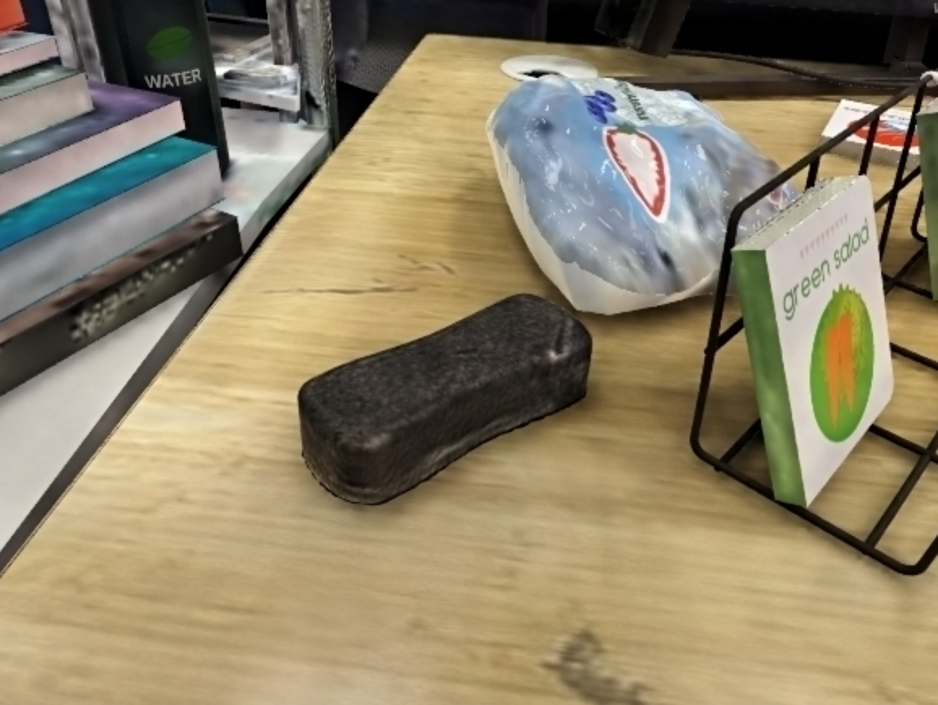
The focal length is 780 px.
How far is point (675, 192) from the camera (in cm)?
39.2
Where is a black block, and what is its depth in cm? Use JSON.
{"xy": [502, 366], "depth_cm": 31.6}
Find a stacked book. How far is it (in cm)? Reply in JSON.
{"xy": [38, 262], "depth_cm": 42.5}
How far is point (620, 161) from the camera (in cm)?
39.9
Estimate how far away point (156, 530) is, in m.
0.28
